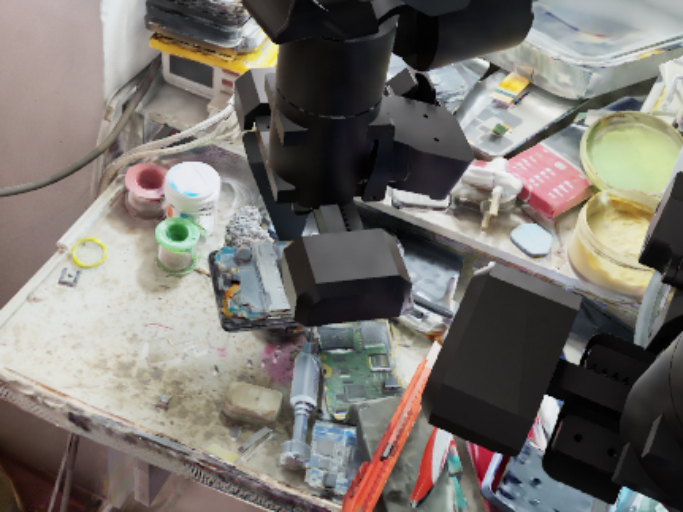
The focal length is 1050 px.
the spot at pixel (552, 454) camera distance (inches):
15.1
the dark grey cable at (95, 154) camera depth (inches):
29.4
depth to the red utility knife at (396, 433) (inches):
23.9
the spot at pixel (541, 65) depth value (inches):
30.6
